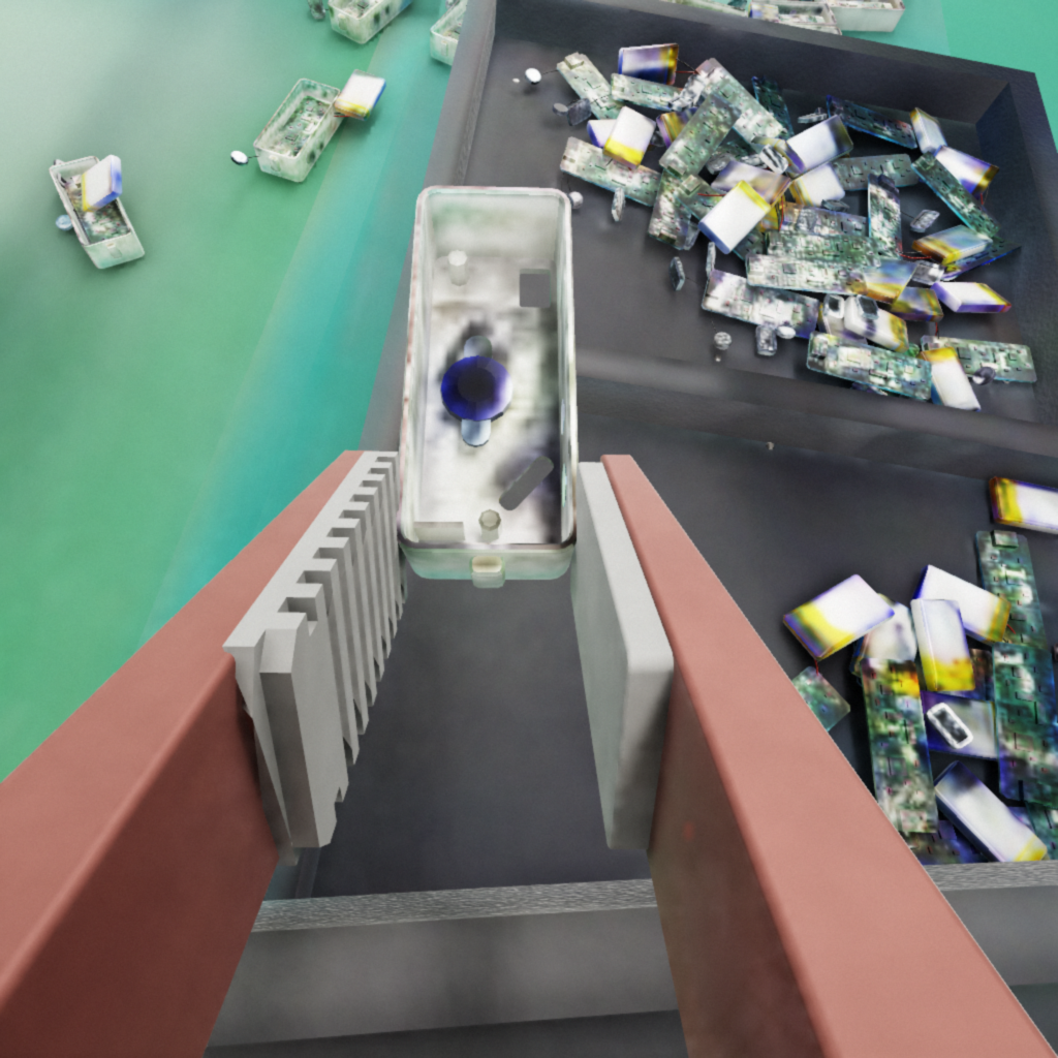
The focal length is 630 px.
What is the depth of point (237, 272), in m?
0.31
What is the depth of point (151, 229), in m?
0.32
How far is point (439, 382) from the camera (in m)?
0.10
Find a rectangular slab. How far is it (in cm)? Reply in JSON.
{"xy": [925, 123], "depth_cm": 32.4}
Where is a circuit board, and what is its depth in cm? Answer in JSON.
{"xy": [909, 809], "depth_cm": 19.5}
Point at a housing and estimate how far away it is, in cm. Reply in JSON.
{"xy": [489, 407], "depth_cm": 9.5}
